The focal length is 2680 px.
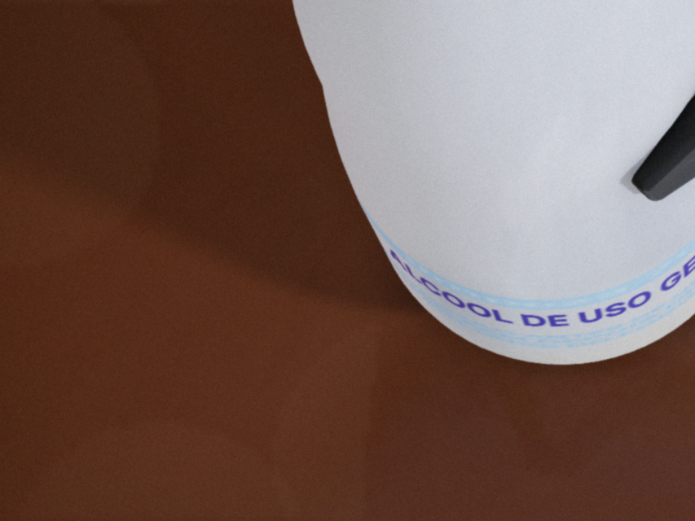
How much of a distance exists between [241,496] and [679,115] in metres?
0.20

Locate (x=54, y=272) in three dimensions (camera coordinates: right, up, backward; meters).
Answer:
(-0.070, -0.003, -0.637)

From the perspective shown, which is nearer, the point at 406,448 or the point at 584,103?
the point at 584,103

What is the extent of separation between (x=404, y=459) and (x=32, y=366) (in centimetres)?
9.2

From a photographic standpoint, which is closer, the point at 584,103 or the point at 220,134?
the point at 584,103

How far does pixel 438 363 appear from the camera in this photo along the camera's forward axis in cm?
61.7

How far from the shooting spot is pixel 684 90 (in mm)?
450

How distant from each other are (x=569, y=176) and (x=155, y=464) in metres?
0.20

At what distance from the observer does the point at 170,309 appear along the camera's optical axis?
63.1 centimetres

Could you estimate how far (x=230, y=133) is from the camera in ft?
2.10

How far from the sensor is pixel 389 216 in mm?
507

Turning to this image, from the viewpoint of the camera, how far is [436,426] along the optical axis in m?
0.61

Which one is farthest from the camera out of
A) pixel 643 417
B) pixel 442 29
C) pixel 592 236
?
pixel 643 417

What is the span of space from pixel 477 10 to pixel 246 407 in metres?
0.23

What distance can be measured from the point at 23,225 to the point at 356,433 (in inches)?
3.80

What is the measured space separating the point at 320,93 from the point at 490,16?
233mm

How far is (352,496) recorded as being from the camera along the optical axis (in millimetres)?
613

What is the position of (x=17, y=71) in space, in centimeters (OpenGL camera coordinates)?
(-8.0, 4.6, -65.1)

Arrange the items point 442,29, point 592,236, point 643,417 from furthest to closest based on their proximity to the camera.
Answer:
point 643,417
point 592,236
point 442,29

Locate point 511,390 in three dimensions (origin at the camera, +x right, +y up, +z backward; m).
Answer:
(0.037, -0.030, -0.613)

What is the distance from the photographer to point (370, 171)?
1.610 feet

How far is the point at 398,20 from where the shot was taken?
0.41 m
